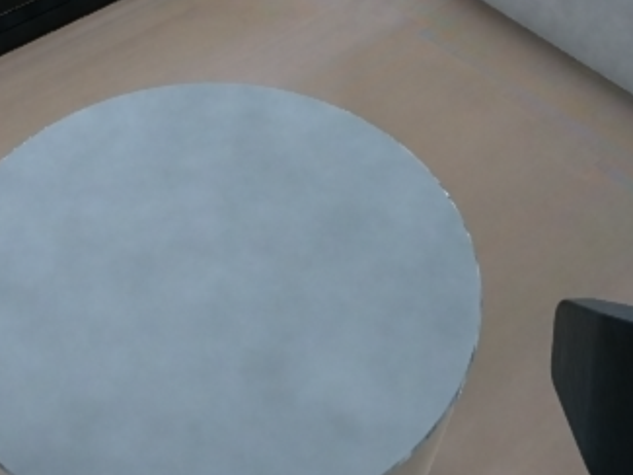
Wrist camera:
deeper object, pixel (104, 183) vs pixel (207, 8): pixel (207, 8)
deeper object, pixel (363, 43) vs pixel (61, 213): pixel (363, 43)
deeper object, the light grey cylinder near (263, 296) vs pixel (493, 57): pixel (493, 57)
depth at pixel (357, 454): 3.1 inches
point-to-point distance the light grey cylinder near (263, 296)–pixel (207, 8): 7.5 inches
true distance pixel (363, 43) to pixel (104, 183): 6.7 inches
